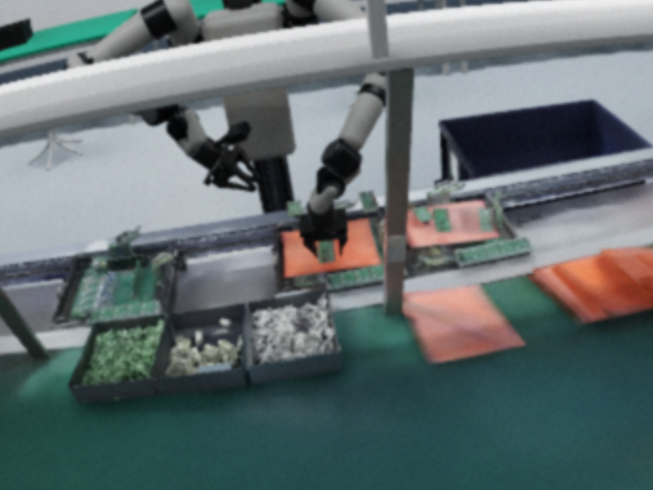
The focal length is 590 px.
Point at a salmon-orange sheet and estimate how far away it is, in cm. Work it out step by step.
Pixel: (456, 316)
Endpoints: (410, 329), (502, 314)
Size in the image = √((502 - 410)² + (329 - 314)²) = 93 px
True size ≈ 17.6 cm
Depth = focal length × true size / size in the image = 590 × 17.6 / 93 = 111.7 cm
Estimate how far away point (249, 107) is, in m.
1.483
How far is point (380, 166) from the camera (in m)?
3.116
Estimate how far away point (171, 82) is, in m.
0.764
